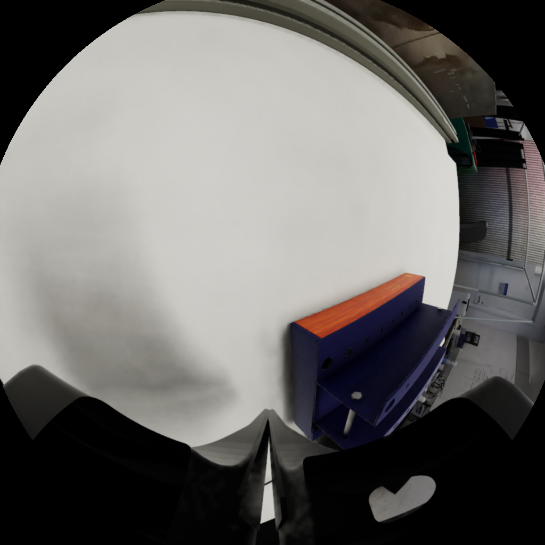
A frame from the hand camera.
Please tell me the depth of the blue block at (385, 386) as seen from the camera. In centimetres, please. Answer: 10.2
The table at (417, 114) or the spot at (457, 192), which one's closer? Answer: table at (417, 114)
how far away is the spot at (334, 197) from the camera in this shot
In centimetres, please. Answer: 14.0
